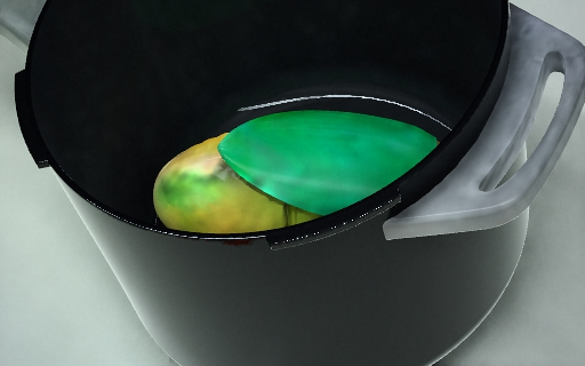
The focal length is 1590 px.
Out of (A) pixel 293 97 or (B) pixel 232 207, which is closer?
(B) pixel 232 207

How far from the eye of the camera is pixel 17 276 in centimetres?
43.5

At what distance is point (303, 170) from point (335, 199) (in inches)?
0.41

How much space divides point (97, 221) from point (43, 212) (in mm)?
104

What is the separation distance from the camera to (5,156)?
18.24 inches

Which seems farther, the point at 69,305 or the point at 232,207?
the point at 69,305

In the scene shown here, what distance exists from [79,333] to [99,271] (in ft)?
0.065

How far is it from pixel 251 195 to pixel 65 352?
0.070m

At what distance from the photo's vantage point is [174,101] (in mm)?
435

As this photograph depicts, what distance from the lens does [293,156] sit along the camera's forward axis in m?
0.387

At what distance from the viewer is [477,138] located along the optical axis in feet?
1.109

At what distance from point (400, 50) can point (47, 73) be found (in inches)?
4.11

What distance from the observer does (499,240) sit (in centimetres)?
37.5

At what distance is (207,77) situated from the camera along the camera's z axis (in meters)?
0.439

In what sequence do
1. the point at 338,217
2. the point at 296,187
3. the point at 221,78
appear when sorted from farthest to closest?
the point at 221,78 > the point at 296,187 > the point at 338,217

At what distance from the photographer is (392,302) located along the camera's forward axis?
357mm

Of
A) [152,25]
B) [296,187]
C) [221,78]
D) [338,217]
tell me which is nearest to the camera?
[338,217]

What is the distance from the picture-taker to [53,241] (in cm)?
44.1

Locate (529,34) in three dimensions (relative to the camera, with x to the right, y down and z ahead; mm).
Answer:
(52, -33, 350)

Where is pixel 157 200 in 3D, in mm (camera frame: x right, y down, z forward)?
(-34, 4, 404)

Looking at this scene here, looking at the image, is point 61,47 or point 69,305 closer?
point 61,47

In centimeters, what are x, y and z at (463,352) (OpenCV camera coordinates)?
(4.3, 4.2, 39.7)

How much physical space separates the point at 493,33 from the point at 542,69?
43mm
